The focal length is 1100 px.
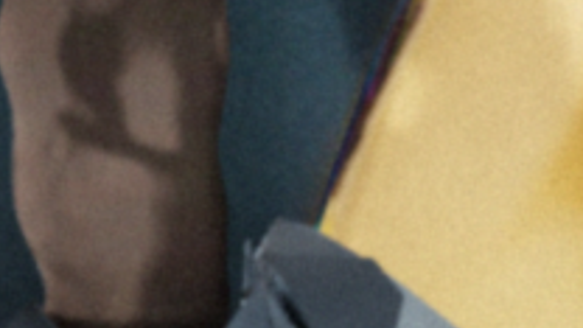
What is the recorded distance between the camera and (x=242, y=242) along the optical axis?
0.615ft

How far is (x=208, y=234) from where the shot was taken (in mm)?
124

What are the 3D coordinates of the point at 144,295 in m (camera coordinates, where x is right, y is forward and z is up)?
(-0.017, 0.127, -0.015)

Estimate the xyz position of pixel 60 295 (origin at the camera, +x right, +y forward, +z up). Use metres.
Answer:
(-0.027, 0.126, -0.015)

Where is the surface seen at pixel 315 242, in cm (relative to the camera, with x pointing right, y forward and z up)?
(0.2, 11.7, -0.8)

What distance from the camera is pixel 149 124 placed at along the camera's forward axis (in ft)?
0.388

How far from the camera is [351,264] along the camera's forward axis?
0.365 feet

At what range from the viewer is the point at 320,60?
0.540 ft

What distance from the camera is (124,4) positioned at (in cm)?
11.5

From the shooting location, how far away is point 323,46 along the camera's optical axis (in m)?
0.163

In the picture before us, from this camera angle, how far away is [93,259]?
0.123 meters

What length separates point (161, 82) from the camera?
0.117m

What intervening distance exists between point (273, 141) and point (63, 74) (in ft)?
0.202
